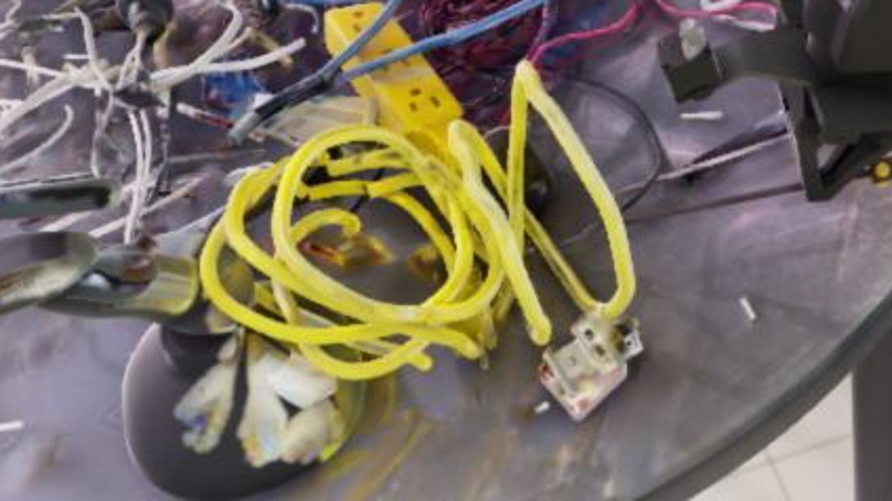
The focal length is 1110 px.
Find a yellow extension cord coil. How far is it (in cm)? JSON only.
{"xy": [320, 158], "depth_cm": 65.1}
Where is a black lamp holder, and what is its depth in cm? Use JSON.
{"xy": [148, 5], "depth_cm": 78.9}
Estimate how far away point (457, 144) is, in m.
0.557
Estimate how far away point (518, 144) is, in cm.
63.6
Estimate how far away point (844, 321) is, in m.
0.619
